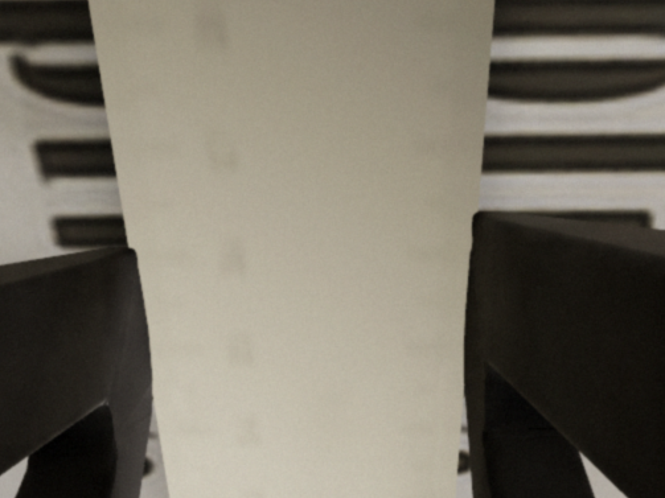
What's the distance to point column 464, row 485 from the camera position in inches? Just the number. 5.8
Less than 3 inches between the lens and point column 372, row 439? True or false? false
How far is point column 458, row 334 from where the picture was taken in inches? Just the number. 3.8
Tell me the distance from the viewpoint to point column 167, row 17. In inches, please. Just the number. 3.1
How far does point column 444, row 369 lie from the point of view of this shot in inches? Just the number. 3.9
